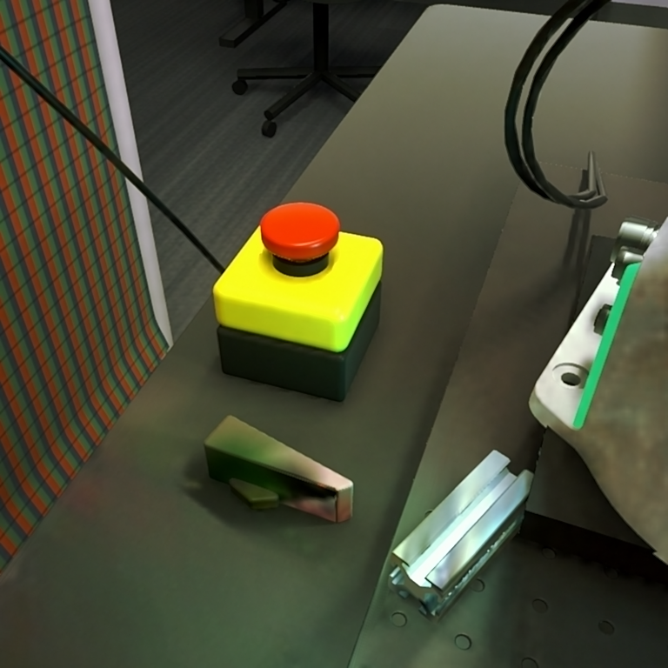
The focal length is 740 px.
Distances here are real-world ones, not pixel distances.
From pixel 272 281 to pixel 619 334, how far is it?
173 mm

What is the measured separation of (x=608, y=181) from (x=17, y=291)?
2.653ft

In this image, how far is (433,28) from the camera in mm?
834

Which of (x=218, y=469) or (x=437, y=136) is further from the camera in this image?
(x=437, y=136)

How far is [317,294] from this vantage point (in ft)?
1.201

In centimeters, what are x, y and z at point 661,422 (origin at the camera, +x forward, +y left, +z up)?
(25.9, -11.4, -3.1)

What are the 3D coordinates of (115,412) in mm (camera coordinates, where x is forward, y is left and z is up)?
(1332, 393, -141)

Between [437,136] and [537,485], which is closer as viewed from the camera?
[537,485]

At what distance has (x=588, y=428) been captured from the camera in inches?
11.59

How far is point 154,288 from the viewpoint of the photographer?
1402 millimetres

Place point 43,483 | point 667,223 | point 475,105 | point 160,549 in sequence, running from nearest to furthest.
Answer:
point 667,223, point 160,549, point 475,105, point 43,483

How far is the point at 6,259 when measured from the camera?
1.001 metres

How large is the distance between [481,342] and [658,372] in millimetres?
162

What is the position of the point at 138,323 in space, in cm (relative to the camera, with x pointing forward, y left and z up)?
(138.6, 36.4, 1.9)

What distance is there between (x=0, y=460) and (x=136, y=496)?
2.705ft

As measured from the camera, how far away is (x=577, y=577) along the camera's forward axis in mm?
305

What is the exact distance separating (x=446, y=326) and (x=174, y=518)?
0.196m

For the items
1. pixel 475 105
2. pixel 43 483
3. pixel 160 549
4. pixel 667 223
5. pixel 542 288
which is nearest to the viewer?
pixel 667 223

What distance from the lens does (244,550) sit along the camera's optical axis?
1.079ft

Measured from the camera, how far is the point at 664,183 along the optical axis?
54.8 centimetres

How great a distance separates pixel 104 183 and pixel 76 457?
1.494 ft

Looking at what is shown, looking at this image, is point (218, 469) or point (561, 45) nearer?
point (561, 45)

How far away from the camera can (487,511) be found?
30.0cm
